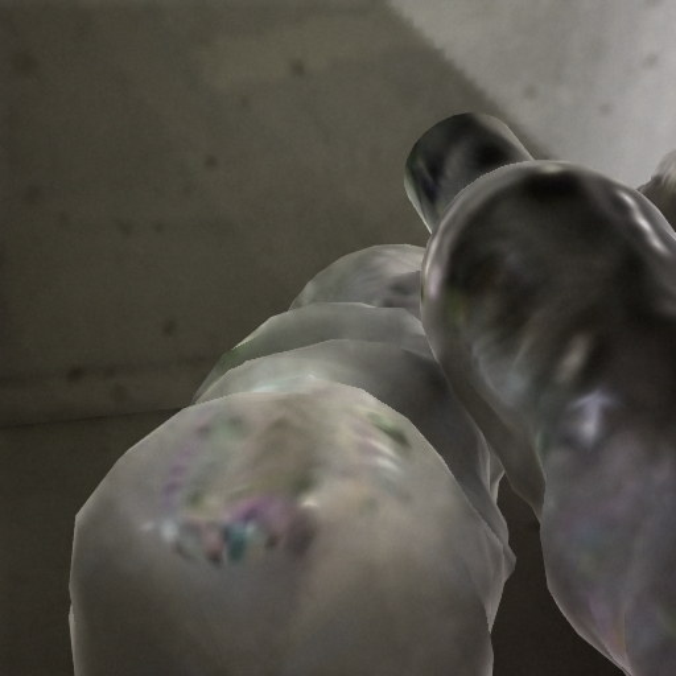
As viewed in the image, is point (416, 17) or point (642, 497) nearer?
point (642, 497)

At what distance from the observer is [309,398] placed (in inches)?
7.66

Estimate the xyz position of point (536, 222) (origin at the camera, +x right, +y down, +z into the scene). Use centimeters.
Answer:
(3.5, -2.0, 21.3)

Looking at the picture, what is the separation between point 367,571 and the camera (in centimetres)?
17.5

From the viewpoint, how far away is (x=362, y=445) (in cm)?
18.6

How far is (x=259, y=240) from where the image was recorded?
0.408 meters

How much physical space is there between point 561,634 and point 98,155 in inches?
8.48

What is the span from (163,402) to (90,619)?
8.66 inches

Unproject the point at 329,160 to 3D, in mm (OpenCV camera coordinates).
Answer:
(-3, -59, 408)

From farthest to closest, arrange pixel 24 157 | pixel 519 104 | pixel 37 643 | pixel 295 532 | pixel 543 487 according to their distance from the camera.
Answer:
1. pixel 519 104
2. pixel 24 157
3. pixel 37 643
4. pixel 543 487
5. pixel 295 532

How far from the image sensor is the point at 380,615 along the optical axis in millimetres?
176

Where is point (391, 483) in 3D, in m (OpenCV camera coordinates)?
(0.008, 0.022, 0.181)

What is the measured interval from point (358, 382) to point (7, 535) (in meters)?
0.139

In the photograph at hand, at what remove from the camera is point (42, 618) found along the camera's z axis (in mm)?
275

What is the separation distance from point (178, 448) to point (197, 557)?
0.020 meters

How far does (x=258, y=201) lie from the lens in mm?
405

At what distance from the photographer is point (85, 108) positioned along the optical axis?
1.266 ft

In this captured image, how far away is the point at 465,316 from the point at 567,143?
0.229 metres

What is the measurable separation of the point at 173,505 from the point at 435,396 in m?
0.066

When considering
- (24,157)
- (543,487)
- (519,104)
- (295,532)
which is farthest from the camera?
(519,104)

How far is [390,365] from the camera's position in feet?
0.742

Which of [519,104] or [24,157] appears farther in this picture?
[519,104]

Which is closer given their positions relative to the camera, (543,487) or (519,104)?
(543,487)
